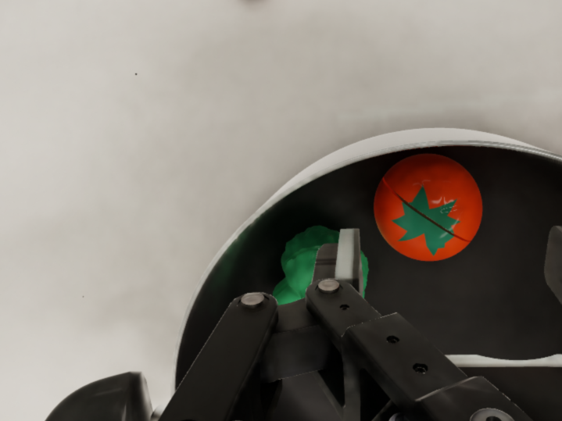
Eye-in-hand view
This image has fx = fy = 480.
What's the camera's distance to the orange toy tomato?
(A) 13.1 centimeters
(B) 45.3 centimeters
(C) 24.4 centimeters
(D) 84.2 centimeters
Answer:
C
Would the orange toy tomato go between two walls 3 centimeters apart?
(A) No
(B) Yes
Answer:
A
